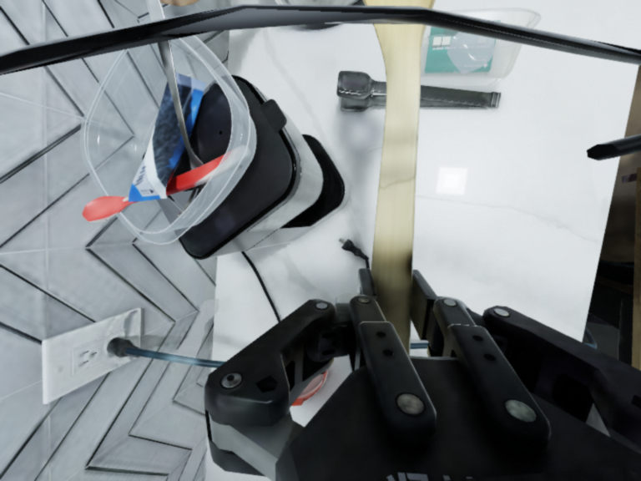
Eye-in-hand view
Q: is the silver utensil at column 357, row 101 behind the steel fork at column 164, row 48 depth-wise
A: Yes
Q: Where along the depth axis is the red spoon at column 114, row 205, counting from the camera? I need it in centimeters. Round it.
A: I'd estimate 27 cm.
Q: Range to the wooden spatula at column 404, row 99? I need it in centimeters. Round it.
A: The depth is 15 cm.
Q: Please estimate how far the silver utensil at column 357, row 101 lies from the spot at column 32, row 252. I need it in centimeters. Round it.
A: They're about 48 cm apart.
